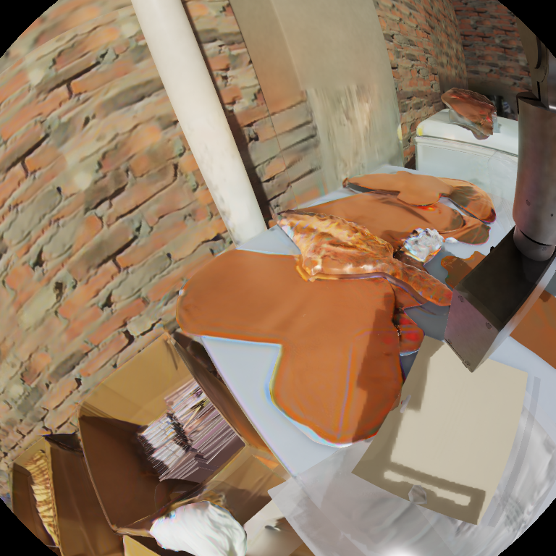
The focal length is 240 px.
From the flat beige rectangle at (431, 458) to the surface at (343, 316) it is 229 mm.
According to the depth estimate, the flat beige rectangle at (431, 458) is 167 mm from the camera.
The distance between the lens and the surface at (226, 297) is 450 mm.
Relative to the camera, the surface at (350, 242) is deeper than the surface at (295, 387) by 130 mm.
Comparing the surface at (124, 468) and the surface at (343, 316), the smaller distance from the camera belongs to the surface at (343, 316).
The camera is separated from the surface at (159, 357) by 654 mm.
